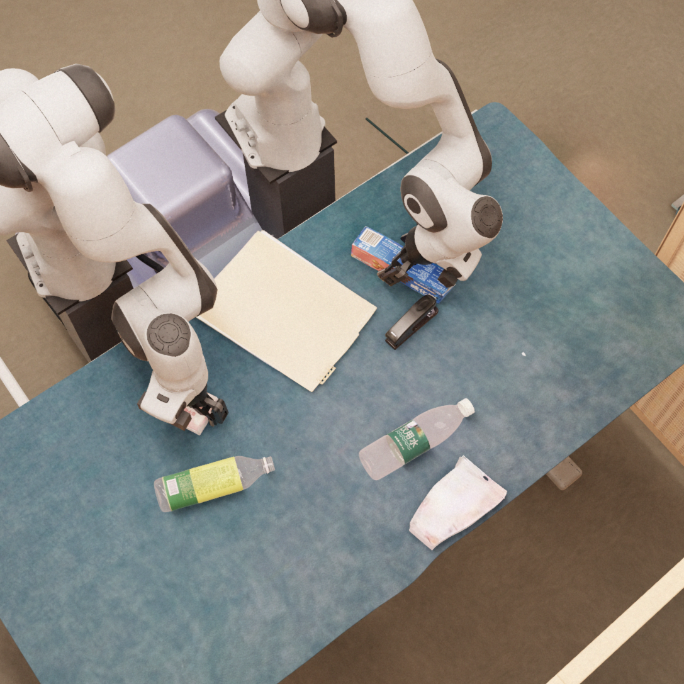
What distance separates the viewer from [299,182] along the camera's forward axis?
2.37 meters

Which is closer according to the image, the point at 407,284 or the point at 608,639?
the point at 608,639

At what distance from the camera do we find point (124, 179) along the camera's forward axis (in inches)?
90.18

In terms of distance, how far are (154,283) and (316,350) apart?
40.2 centimetres

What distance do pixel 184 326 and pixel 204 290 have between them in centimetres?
9.9

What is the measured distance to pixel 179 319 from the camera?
1800 mm

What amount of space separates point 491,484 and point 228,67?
0.87 m

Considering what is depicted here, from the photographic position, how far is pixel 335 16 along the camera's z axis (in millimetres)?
1701

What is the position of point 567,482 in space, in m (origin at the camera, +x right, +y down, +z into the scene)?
(0.551, 0.345, 2.788)

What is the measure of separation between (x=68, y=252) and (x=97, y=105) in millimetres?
521

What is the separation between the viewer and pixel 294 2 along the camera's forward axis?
169.7cm

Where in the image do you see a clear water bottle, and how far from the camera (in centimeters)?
[428,424], 202.5 centimeters

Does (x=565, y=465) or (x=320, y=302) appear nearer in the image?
(x=320, y=302)

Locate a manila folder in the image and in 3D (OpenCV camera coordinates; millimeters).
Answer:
(280, 317), at (-119, -47, 2181)

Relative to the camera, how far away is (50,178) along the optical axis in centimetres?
159.3

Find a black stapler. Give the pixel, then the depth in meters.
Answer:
(394, 337), 2.127 meters

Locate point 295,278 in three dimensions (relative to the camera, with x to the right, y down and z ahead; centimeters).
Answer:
(-9.1, -12.4, 221.6)

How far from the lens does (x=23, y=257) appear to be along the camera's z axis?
223.9 cm

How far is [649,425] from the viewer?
2808mm

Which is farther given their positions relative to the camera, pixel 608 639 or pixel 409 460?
pixel 409 460
